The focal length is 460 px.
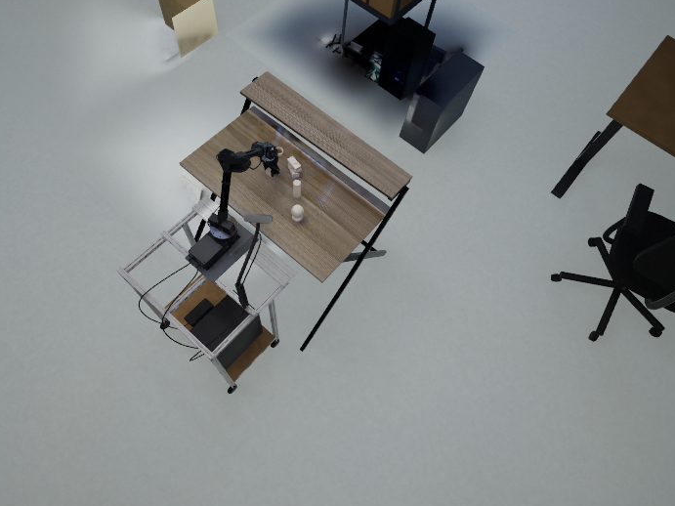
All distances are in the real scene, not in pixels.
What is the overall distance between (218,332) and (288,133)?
91.3 centimetres

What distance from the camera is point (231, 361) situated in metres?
2.096

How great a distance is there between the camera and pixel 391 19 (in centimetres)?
283.4

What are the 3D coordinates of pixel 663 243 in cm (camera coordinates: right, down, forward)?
(128.8, -3.7, 183.2)

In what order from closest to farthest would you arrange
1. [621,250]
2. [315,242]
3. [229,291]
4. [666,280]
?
[229,291] → [315,242] → [666,280] → [621,250]

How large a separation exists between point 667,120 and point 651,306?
3.026 feet

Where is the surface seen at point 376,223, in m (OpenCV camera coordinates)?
(0.159, -0.122, 1.897)

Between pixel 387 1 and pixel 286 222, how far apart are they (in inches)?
67.45

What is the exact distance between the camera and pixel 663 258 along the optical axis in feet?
6.225

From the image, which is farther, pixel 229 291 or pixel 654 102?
pixel 654 102

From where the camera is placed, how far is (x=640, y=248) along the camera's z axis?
2239mm

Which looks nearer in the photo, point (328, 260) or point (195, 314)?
point (328, 260)

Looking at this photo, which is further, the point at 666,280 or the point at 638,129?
the point at 638,129

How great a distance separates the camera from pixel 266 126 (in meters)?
2.057

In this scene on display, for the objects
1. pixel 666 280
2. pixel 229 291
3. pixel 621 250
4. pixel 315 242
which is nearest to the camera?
pixel 229 291

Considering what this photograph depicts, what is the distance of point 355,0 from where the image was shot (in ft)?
9.445

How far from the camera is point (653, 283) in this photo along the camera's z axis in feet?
7.097

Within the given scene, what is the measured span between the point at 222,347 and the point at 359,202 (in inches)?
31.41

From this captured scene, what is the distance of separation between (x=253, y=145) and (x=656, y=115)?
6.493 feet

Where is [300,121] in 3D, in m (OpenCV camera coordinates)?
(-0.155, -0.545, 1.915)

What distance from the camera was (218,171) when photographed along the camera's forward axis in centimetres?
193.7

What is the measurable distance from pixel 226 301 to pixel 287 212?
0.465 m

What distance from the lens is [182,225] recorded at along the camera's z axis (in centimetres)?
183.9
